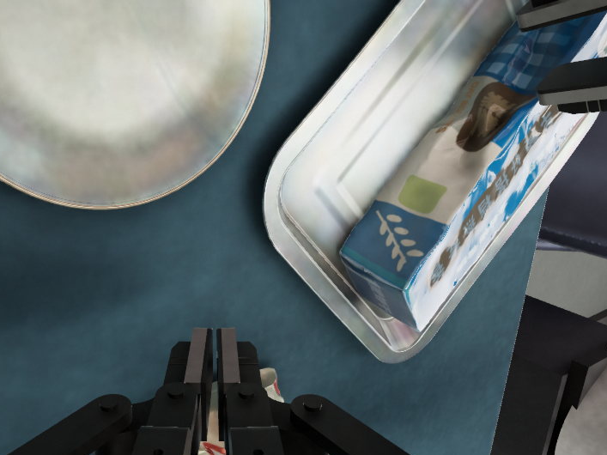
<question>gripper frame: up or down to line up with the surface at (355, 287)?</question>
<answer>Down.</answer>
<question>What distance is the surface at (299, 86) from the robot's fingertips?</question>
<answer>13.9 cm.</answer>
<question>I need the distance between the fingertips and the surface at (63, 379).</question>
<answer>8.4 cm.</answer>
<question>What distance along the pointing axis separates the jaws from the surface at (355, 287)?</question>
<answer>12.3 cm.</answer>
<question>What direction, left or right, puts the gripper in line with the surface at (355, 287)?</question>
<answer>Right.</answer>
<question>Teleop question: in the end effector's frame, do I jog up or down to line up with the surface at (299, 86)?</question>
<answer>Up.</answer>
